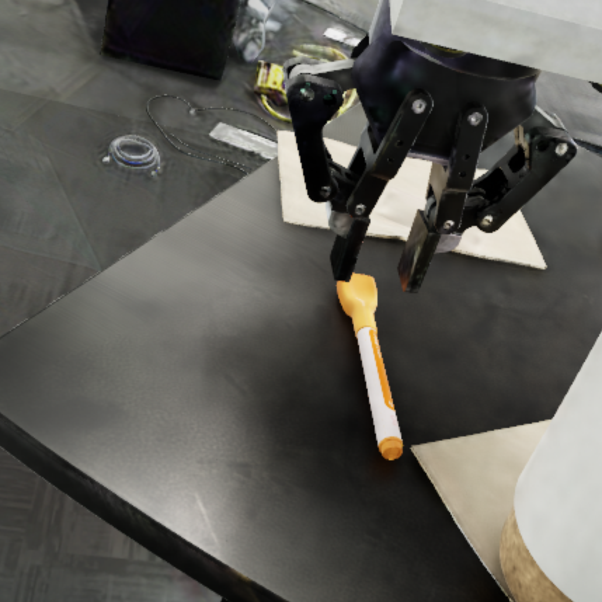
Input: I'm trying to figure out if the orange marker at <366, 336> or point <494, 592> is closer to the camera. Which?
Output: Point <494, 592>
Input: camera distance: point <469, 267> less than point <239, 444>?
Output: No
Input: I need to know if point <553, 362> is closer than 0.2 metres to the camera.
Output: No
Input: Give the depth of point <131, 183> relative to the camera. Report lengths in metres.
Output: 2.327 metres
Input: Compute the depth of point <63, 476> in camera coordinates. Report lengths in metres.
Output: 0.353 metres
Input: Give the depth of point <129, 403> relative to the camera. Report lengths in metres.
Output: 0.382 metres
